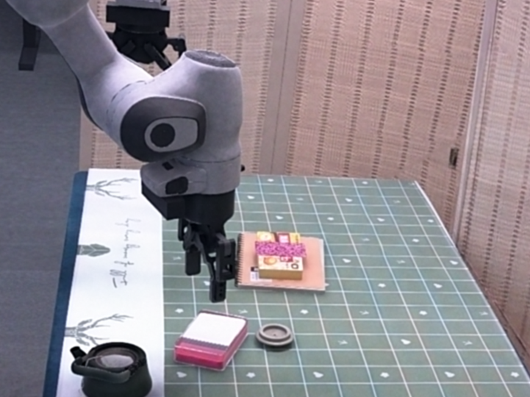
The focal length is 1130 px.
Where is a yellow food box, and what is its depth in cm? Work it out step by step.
Pixel: (280, 265)
Endpoints: (258, 267), (302, 268)
Size in the image = √((302 - 258)² + (268 - 267)²) = 44 px
Actual size ≈ 7.6 cm
Distance from the camera = focal length · actual size / size in the image = 1130 · 7.6 / 44 = 195.2 cm
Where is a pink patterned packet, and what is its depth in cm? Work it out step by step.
Pixel: (283, 247)
Endpoints: (255, 248), (305, 250)
Size in the image = √((305 - 255)² + (250 - 248)²) = 50 px
Actual size ≈ 8.8 cm
Distance from the camera = focal length · actual size / size in the image = 1130 · 8.8 / 50 = 198.9 cm
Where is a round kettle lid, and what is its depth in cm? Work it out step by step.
Pixel: (268, 331)
Endpoints: (255, 334), (293, 334)
Size in the image = 293 - 255 = 38 px
Actual size ≈ 6.0 cm
Distance from the camera = focal length · actual size / size in the image = 1130 · 6.0 / 38 = 178.4 cm
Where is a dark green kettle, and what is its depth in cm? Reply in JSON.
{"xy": [104, 387], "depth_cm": 151.2}
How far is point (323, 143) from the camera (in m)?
2.639
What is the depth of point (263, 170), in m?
2.681
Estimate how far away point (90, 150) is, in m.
2.700
